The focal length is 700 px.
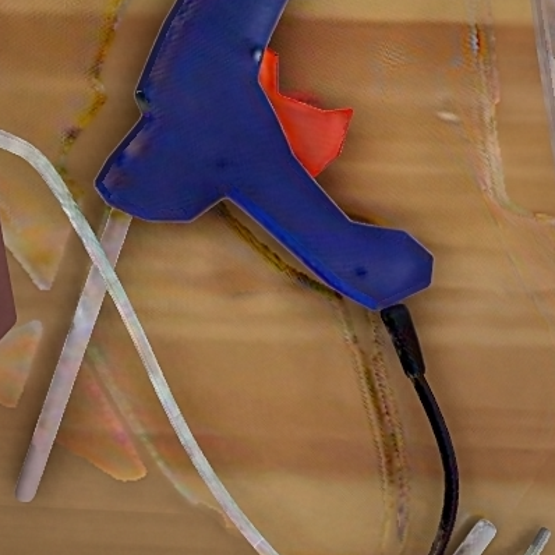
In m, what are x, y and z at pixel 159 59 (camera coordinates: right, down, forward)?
(-0.036, -0.066, 0.215)

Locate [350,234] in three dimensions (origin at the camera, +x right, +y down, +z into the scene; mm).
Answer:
(22, -13, 218)

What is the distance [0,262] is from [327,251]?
0.133 m

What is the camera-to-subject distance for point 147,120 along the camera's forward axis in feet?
0.713

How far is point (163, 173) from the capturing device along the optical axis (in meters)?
0.217

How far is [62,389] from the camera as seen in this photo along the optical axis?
9.03 inches

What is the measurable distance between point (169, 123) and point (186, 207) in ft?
0.085

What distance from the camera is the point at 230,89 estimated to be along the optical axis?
21.4cm

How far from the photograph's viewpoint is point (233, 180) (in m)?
0.218

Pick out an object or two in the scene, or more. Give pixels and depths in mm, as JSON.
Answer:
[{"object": "blue hot glue gun", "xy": [193, 151], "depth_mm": 216}, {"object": "glue stick", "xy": [477, 543], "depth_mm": 239}]

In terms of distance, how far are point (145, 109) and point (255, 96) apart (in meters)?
0.034

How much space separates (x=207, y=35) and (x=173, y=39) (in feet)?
0.034

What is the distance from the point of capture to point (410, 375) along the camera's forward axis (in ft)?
0.725

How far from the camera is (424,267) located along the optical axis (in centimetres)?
21.8

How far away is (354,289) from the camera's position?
0.719ft
